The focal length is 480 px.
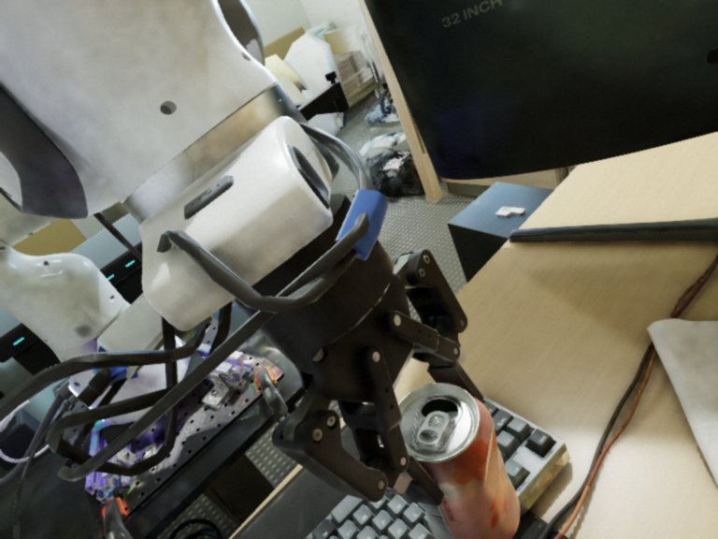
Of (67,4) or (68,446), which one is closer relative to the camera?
(67,4)

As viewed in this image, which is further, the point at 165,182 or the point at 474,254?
the point at 474,254

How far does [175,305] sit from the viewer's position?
15.1 centimetres

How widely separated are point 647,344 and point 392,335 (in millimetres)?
378

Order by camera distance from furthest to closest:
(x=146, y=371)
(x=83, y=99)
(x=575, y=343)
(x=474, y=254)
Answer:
(x=474, y=254) → (x=146, y=371) → (x=575, y=343) → (x=83, y=99)

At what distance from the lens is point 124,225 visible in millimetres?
1204

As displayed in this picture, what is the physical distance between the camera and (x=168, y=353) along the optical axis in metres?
0.15

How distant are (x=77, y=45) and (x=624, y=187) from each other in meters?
0.76

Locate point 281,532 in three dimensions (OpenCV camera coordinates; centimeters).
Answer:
(-7.9, 27.1, 49.6)

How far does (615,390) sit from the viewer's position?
480 mm

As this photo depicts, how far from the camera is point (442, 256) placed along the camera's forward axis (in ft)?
6.92

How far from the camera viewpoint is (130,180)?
18.4 cm

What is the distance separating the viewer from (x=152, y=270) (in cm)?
15.6

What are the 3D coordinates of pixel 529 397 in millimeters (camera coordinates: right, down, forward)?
(181, 136, 512)

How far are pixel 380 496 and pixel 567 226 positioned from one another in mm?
561

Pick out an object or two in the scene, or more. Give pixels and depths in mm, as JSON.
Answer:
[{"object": "red cable", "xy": [572, 518], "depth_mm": 396}]

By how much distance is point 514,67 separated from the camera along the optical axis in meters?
0.54

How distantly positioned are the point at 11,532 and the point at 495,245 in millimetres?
1172
